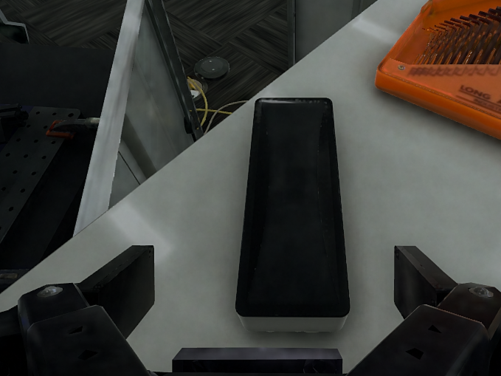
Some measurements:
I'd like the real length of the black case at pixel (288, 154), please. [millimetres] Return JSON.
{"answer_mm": 123}
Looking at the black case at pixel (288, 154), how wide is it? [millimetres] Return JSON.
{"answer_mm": 46}
